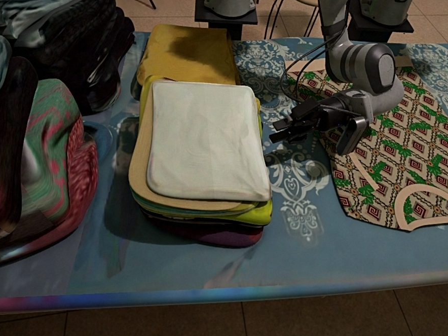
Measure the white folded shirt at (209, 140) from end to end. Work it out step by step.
Physical span ≈ 23.0 cm
Edge pixels: (151, 138), (261, 143)
Span in the image = √((261 − 151)² + (143 − 138)²) = 110 px
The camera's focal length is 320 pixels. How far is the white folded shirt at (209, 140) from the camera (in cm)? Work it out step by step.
Distance = focal length × physical span ÷ span in the image = 320 × 23.0 ÷ 110 = 66.9 cm
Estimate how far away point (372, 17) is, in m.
1.240
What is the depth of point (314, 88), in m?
0.987
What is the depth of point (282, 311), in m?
1.004
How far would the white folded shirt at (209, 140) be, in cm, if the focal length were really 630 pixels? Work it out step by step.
Distance = focal length × physical span ÷ span in the image = 630 × 23.0 ÷ 110 = 131.7 cm
